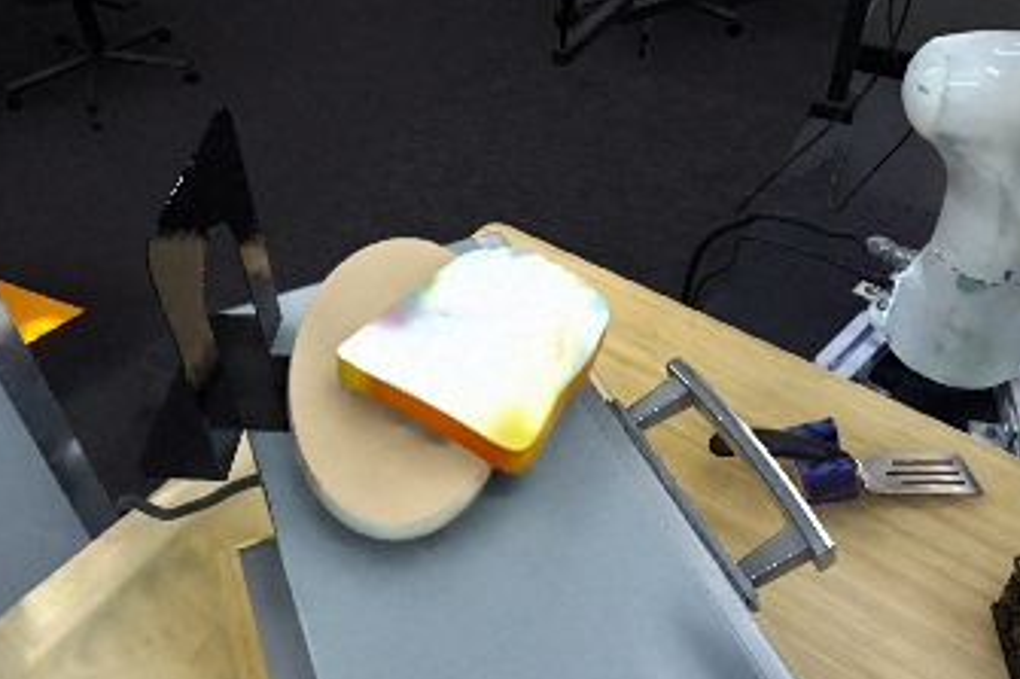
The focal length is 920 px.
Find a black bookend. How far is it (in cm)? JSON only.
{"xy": [239, 369], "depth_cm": 53.0}
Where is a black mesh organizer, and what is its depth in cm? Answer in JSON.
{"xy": [1003, 619], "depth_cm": 63.8}
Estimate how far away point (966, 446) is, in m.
0.78
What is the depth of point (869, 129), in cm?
151.9
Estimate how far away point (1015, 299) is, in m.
0.95
